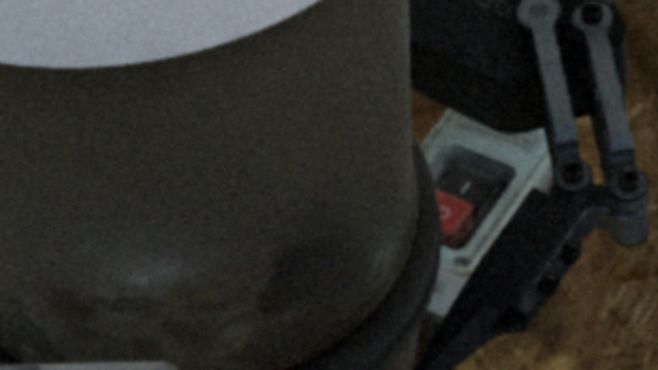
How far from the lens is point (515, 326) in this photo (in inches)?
16.88

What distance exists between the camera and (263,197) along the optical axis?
1.062ft

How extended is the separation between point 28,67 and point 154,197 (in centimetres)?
3.6

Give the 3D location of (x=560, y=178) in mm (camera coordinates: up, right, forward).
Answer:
(1, 55, 427)

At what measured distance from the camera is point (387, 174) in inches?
13.90

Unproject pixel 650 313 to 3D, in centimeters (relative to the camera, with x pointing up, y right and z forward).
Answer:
(-4.8, 12.0, 66.8)

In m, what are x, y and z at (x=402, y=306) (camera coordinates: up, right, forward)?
(-0.026, 0.016, 0.372)

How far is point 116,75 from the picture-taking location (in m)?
0.29

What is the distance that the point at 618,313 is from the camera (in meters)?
0.67

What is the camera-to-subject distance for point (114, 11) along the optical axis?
0.28 m

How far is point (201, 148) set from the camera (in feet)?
1.01

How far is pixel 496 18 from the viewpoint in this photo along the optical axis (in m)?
0.46

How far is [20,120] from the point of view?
0.30 metres
